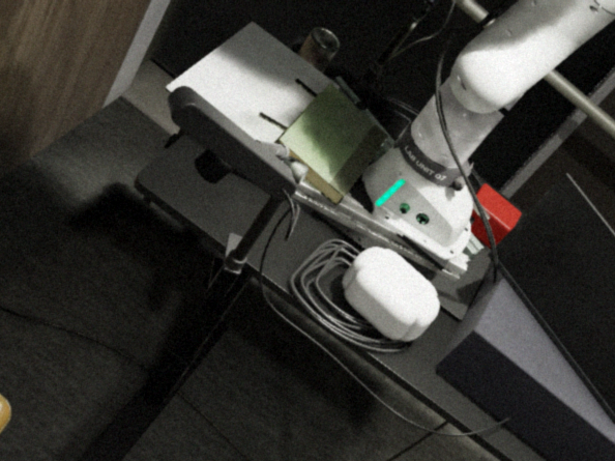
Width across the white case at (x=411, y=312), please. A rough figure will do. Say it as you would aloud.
sixteen centimetres
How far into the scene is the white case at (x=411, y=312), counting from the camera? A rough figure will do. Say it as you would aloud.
one hundred forty-seven centimetres
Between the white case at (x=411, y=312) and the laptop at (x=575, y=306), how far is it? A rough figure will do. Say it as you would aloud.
twenty-seven centimetres
